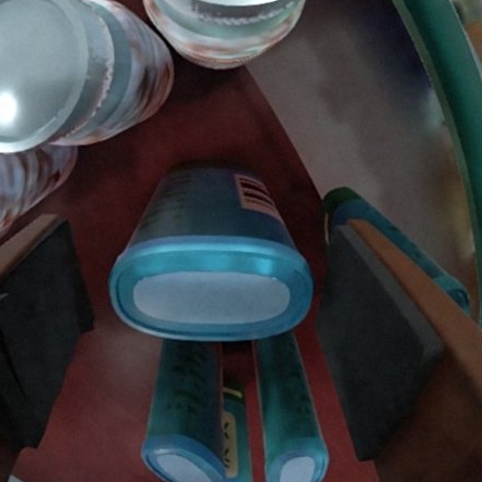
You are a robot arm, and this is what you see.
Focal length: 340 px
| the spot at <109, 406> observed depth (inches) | 7.9 |
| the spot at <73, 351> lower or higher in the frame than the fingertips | lower |
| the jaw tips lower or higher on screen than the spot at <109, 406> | higher |
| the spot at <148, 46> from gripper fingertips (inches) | 2.0 |
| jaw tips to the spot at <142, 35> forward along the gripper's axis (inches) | 0.6 |
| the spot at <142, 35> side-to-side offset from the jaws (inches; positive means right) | -0.5 |
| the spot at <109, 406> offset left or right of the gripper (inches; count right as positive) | -2.5 |
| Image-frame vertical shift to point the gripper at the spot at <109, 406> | down |
